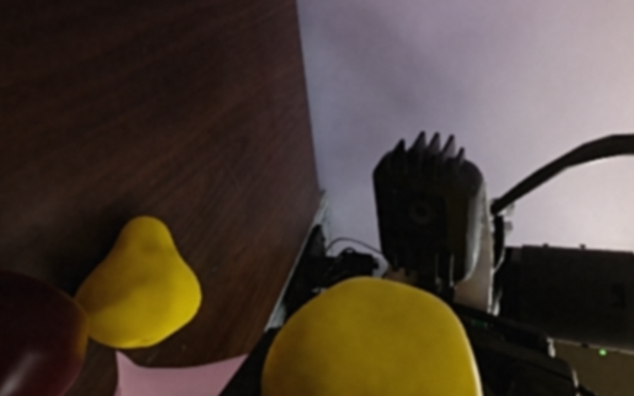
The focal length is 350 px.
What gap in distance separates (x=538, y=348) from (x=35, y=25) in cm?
29.0

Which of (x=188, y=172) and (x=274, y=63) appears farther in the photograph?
(x=274, y=63)

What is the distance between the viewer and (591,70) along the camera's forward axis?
20.75 inches

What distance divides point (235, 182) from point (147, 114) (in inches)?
5.72

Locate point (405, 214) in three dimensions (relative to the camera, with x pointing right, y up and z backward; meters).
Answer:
(0.032, -0.006, -0.120)

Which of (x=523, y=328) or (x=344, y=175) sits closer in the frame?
(x=523, y=328)

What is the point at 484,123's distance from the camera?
2.055ft

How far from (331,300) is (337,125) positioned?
678mm

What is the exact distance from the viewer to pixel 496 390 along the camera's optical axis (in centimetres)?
12.9

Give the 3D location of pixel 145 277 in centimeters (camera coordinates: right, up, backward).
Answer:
(-9.9, -4.6, -21.7)

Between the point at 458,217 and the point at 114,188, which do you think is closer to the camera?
the point at 458,217

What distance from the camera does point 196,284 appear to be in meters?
0.25

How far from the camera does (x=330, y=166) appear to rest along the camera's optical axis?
2.562 ft

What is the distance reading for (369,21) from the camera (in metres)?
0.58

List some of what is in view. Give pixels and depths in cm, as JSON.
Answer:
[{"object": "yellow pear", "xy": [140, 272], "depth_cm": 21.7}]

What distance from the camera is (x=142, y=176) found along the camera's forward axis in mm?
279

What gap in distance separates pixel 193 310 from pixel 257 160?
248mm

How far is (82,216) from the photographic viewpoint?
0.24 metres
